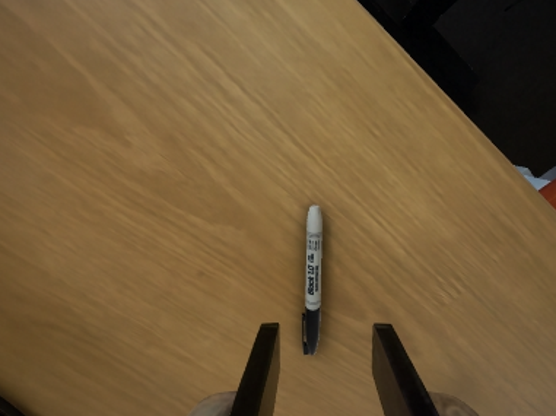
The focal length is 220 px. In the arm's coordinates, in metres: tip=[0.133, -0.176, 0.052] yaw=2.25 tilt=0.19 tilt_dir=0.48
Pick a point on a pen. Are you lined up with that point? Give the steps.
Pen: at (314, 216)
Spot straight below the gripper: (323, 240)
Gap right in the picture ≈ -0.006 m
Gap up in the picture ≈ 0.024 m
Picture right, in the arm's axes = (cos(yaw), sin(yaw)) = (cos(2.25), sin(2.25)) = (-0.628, 0.778)
Picture up, in the arm's axes = (-sin(yaw), cos(yaw)) = (-0.778, -0.628)
Move = gap right × picture right + gap up × picture up = -0.006 × (-0.628, 0.778) + 0.024 × (-0.778, -0.628) = (-0.015, -0.020) m
New position = tip + move = (0.133, -0.176) + (-0.015, -0.020) = (0.118, -0.196) m
Length of the move = √((-0.015)² + (-0.020)²) = 0.025 m
Lined up (within 0.02 m)? 0.025 ≥ 0.02, so no
